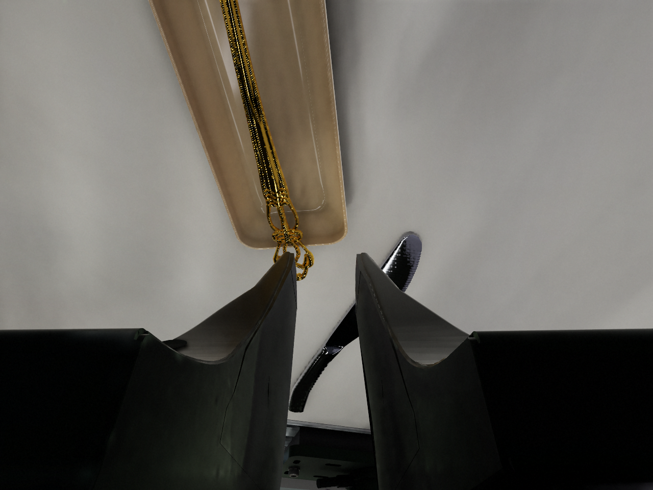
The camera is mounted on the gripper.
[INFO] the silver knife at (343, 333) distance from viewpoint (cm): 30.0
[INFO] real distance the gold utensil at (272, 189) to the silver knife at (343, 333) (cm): 14.6
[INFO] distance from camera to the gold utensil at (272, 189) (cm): 18.1
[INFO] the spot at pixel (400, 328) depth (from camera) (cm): 8.6
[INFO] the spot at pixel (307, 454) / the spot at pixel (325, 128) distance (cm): 33.8
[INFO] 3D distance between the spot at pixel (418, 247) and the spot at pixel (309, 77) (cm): 10.8
